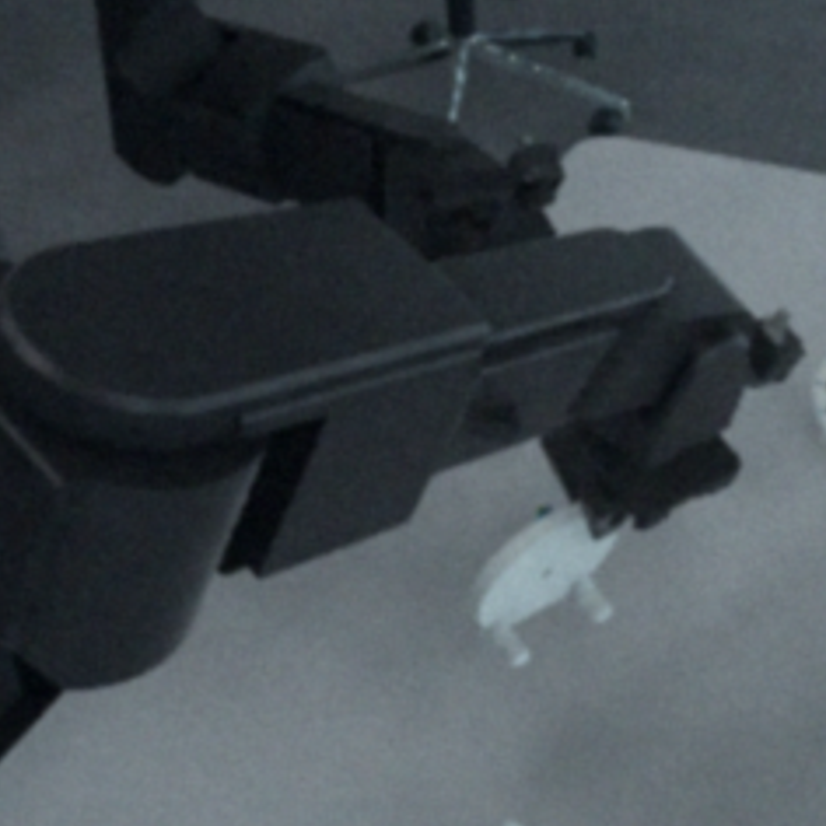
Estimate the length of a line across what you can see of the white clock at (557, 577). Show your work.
Physical size ~ 7.9 cm
Opposite edges: (493, 647), (594, 539)
Size in pixels = sqrt((594 - 493)**2 + (647 - 539)**2) = 148 px
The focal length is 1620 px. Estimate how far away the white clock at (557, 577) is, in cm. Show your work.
Distance = focal length * physical size / size in pixels = 1620 * 7.9 / 148 = 86.5 cm
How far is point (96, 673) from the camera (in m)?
0.493
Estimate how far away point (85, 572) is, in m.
0.465
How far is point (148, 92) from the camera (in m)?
1.184
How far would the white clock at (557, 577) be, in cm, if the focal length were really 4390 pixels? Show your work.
Distance = focal length * physical size / size in pixels = 4390 * 7.9 / 148 = 234.3 cm
